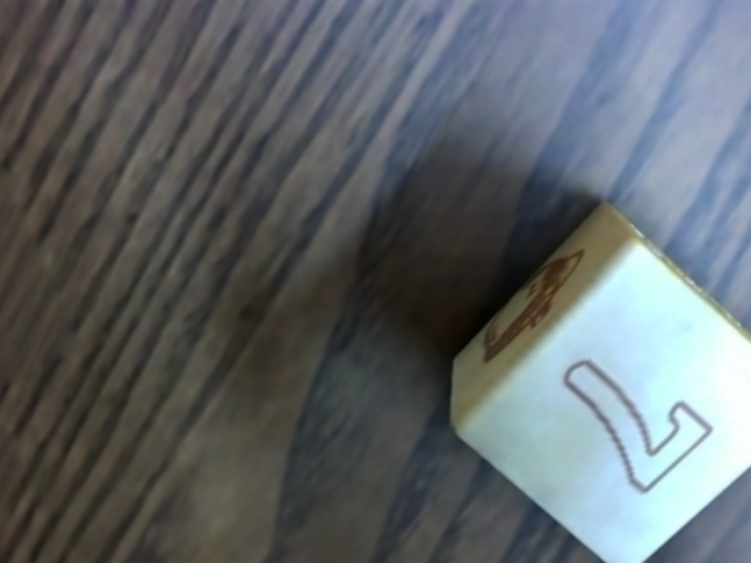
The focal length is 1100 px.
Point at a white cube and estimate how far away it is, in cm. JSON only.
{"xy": [600, 441], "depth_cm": 12.9}
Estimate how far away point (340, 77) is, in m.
0.147
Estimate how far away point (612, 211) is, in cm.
13.8
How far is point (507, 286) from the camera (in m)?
0.154
